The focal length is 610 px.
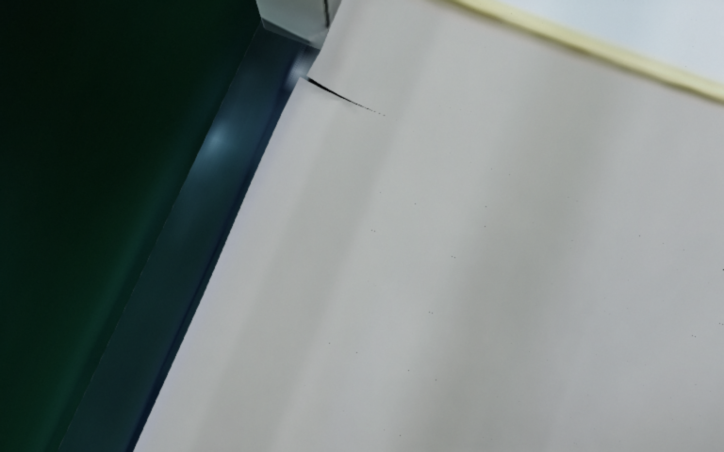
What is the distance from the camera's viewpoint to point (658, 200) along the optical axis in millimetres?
296

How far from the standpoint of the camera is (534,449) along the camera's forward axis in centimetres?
27.5

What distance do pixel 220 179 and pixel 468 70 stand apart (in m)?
0.136

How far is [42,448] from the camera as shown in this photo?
0.287 meters

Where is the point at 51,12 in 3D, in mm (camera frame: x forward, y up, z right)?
(329, 114, -166)

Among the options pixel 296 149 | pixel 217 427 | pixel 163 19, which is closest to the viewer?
pixel 217 427

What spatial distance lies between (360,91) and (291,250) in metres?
0.086

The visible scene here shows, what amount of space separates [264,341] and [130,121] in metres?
0.135

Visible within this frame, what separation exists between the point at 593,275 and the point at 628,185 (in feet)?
0.157

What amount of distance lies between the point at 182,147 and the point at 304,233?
0.080 meters

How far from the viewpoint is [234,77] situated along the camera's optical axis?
0.312m

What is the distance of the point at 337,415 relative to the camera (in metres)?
0.279

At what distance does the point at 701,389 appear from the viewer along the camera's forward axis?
0.916ft

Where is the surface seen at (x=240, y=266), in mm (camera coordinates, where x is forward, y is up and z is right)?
(291, -19, -57)

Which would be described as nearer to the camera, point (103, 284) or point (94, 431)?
point (94, 431)

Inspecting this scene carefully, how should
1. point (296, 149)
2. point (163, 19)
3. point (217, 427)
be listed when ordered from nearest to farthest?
1. point (217, 427)
2. point (296, 149)
3. point (163, 19)

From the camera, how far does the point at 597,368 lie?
0.282m

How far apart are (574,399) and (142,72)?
0.268 meters

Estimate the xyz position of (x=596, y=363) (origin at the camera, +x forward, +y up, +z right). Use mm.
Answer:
(282, -63, 108)

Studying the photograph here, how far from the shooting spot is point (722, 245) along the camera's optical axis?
0.291 m

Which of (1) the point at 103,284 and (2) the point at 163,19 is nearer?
(1) the point at 103,284

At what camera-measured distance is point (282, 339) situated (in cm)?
28.6

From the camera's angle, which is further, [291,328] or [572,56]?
[572,56]
